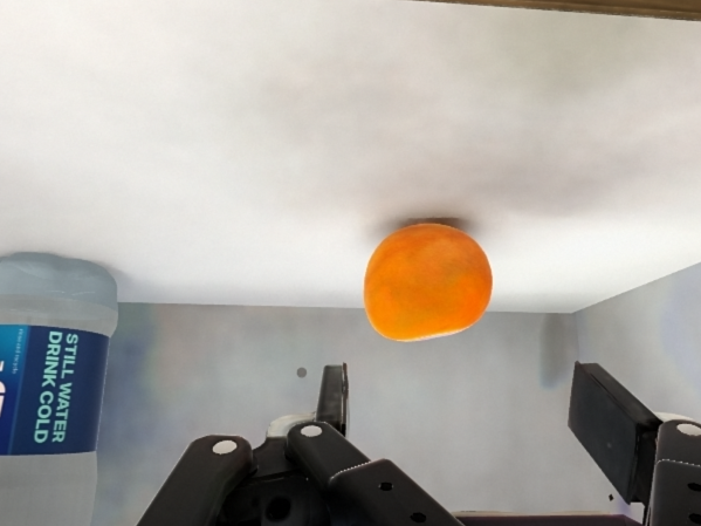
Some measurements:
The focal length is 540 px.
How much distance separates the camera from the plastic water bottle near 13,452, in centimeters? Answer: About 24.8 cm.
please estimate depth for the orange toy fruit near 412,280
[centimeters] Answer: About 20.6 cm.
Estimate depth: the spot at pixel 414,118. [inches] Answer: About 6.2 in.
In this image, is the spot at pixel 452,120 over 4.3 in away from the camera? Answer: Yep.
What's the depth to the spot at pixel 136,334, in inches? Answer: About 15.4 in.
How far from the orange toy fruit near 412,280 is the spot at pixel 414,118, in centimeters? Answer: About 6.9 cm.
